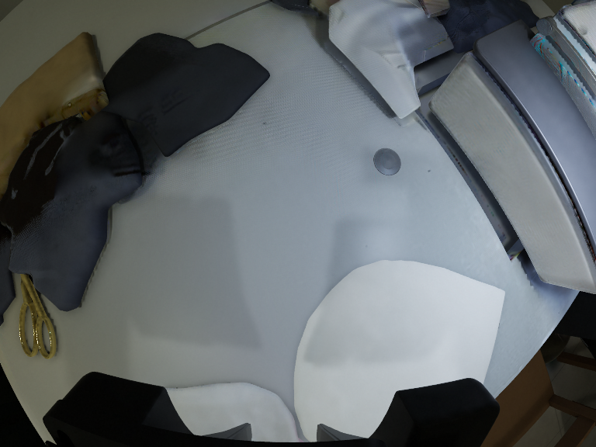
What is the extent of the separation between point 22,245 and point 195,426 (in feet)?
0.785

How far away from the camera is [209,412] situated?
0.641ft

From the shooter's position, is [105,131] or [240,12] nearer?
[105,131]

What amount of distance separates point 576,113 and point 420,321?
0.727 ft

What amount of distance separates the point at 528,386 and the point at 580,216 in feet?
2.221

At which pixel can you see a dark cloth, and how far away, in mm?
(71,174), 211 mm

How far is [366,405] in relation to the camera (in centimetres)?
20.5

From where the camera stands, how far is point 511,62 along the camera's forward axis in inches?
5.68

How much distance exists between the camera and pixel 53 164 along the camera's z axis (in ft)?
0.686

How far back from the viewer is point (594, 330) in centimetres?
36.1

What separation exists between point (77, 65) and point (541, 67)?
455 millimetres

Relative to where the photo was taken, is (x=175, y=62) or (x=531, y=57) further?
(x=175, y=62)

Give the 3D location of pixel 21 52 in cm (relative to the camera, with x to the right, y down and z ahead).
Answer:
(-45.0, -27.8, 25.4)

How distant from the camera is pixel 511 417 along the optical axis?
479 mm

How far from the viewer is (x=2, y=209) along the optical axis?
7.81 inches

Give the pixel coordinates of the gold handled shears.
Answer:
(38,338)

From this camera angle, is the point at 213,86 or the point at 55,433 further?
the point at 213,86

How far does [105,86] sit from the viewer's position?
0.239 m

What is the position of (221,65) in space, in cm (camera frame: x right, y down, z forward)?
(-7.4, -15.2, 24.4)
